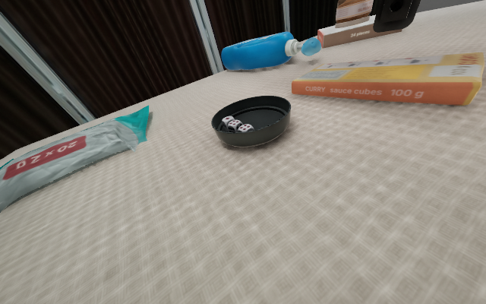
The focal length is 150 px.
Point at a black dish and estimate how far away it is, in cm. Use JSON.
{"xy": [269, 113], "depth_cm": 17.8}
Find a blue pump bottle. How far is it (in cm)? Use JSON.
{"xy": [245, 52], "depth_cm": 37.1}
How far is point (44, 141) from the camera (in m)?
0.331
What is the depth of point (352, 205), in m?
0.082
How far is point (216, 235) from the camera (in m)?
0.086
